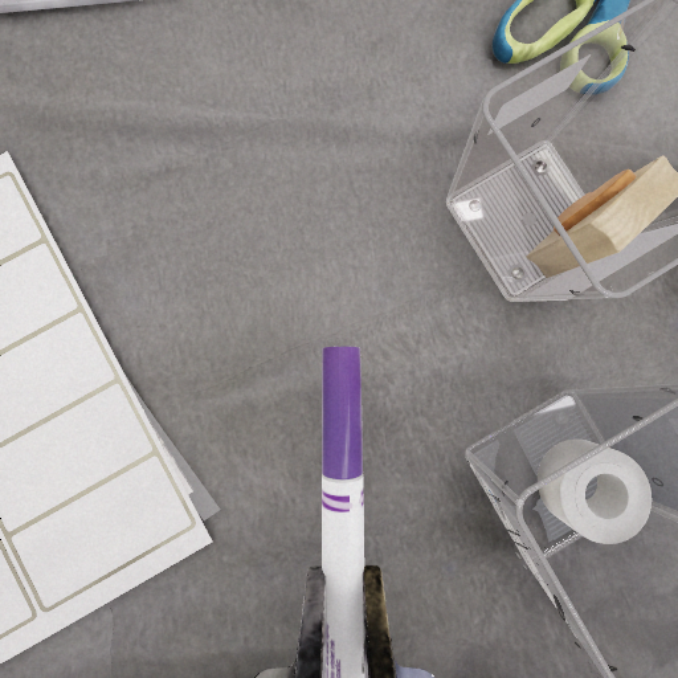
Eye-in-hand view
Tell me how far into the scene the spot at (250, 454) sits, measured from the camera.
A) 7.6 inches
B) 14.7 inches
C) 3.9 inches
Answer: A
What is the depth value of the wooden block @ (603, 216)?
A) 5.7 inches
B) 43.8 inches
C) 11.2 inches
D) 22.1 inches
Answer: A
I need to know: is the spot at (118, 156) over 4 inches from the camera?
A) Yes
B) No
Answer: A
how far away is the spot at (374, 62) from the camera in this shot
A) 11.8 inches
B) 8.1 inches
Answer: B
